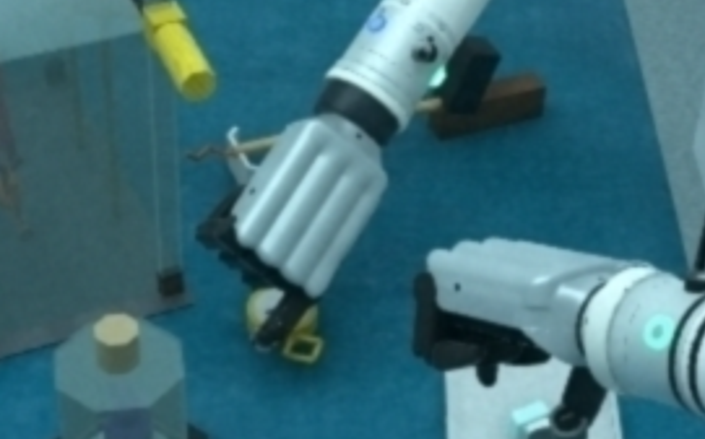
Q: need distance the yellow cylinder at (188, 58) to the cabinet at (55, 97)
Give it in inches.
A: 3.8 inches.
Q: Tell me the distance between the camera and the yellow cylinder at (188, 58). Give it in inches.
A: 38.4 inches.
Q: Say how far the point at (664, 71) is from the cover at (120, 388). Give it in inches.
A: 70.7 inches.
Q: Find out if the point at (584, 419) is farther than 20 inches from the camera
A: Yes.
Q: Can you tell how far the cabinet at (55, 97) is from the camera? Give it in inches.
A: 40.3 inches.
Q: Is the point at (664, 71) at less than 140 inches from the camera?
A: Yes.
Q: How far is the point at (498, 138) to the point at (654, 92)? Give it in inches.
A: 52.0 inches.
